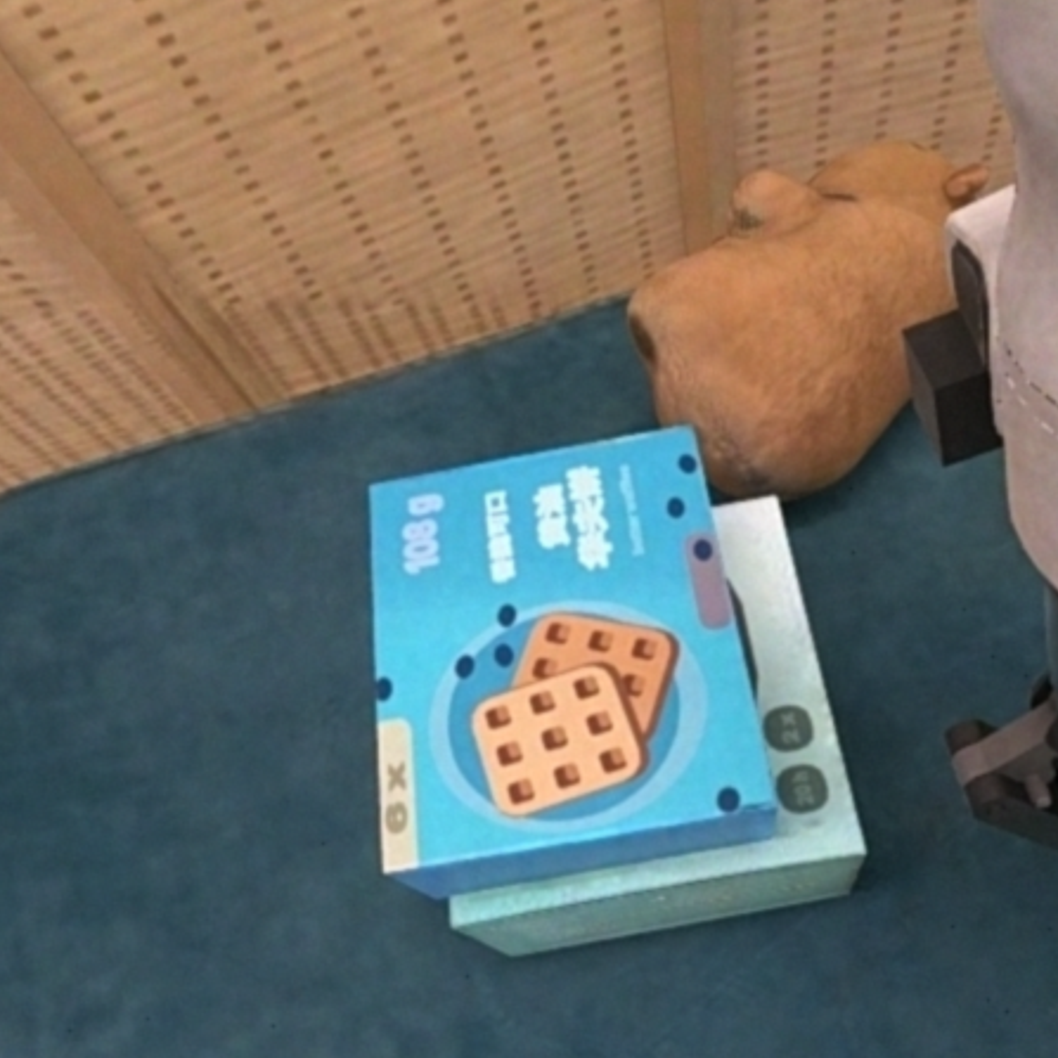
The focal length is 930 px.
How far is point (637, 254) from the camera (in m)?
0.971
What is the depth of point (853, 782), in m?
0.457
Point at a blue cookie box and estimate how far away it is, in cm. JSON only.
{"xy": [614, 689], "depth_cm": 33.1}
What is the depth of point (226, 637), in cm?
53.2
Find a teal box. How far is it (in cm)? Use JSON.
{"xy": [791, 872], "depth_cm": 36.2}
